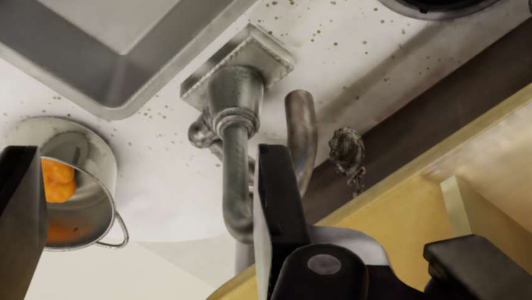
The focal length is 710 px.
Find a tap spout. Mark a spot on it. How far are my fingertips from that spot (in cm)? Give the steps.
Where the fingertips would meet: pixel (150, 178), depth: about 14.7 cm
Tap spout: pixel (239, 164), depth: about 51.7 cm
Forward = object depth - fingertip depth = 51.7 - 14.7 = 37.0 cm
Right of the fingertips: about 3.1 cm
Down from the fingertips: about 4.6 cm
Total distance = sqrt(forward^2 + right^2 + down^2) = sqrt(37.0^2 + 3.1^2 + 4.6^2) = 37.4 cm
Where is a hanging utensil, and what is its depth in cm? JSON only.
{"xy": [346, 164], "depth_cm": 56.3}
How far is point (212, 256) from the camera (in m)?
1.70
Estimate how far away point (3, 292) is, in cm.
11.6
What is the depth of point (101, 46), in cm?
68.2
